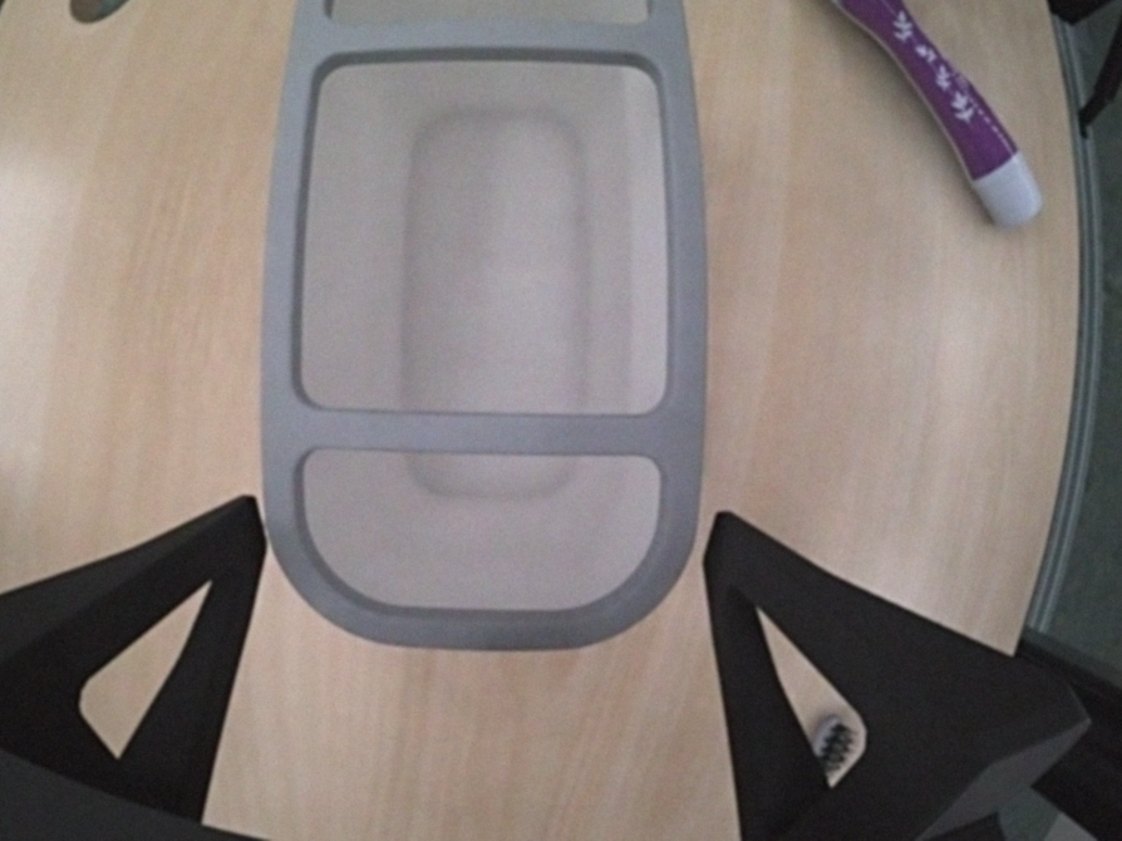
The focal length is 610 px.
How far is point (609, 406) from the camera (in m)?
0.176
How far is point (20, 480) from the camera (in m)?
0.220
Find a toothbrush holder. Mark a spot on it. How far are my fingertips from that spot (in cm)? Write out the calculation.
Where the fingertips would meet: pixel (483, 534), depth ≈ 11.4 cm
Toothbrush holder: pixel (467, 333), depth ≈ 21.3 cm
Ahead = object depth − fingertip depth = 21.3 − 11.4 = 9.9 cm
Right of the fingertips ≈ -0.6 cm
Down from the fingertips ≈ -4.3 cm
Straight-line distance = √(ahead² + right² + down²) = √(9.9² + (-0.6)² + (-4.3)²) = 10.8 cm
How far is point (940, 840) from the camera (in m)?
0.041
